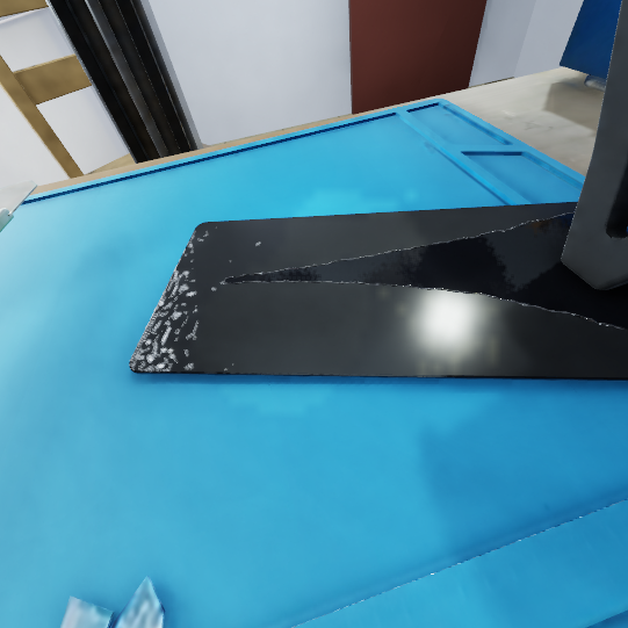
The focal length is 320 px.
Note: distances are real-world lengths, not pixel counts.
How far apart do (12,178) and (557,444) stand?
5.063ft

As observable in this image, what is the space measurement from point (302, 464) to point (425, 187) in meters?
0.122

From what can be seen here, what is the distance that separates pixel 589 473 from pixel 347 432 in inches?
2.01

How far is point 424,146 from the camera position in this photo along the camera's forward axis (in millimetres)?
160

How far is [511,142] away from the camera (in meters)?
0.150

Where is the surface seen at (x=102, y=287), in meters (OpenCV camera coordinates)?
(-0.084, -0.013, 0.125)

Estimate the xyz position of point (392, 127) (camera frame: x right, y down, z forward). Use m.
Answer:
(0.048, -0.115, 0.178)

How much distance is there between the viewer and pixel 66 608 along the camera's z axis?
0.230 feet

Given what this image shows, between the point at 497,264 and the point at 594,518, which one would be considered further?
the point at 497,264

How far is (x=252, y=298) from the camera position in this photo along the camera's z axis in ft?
0.357

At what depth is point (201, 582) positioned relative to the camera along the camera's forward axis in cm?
7.2

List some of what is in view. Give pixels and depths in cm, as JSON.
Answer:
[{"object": "black phone screen", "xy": [351, 274], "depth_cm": 11.0}]

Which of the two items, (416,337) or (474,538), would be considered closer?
(474,538)

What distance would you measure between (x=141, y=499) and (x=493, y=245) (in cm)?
12.7

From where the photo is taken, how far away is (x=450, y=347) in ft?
0.298

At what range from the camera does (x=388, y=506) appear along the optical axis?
0.075 m

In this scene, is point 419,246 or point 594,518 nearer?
point 594,518

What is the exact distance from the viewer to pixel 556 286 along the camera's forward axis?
98mm
